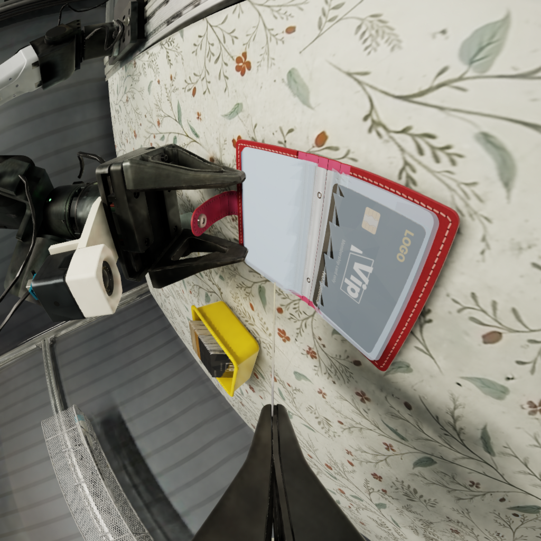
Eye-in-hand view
1. sideways and vertical correction to aim the gripper at the red card holder at pixel (295, 186)?
The in-plane displacement between the gripper axis and the red card holder at pixel (295, 186) amounts to 0.013 m right and 0.081 m up.
2. wrist cam: the grey card at pixel (323, 263) above or below the jaws' center line, how far
The gripper's vertical error to the grey card at pixel (323, 263), expressed in its own frame, is 0.037 m up.
3. Is the grey card at pixel (323, 263) leftwards compared to the claw?
No
4. Are the gripper fingertips closer than 0.087 m to the yellow tray at pixel (222, 318)?
No
5. How far should I advance the hand so its fingertips are level with the red card holder at pixel (295, 186)?
In the gripper's forward direction, the gap from the tips to the red card holder at pixel (295, 186) measures 0.088 m.
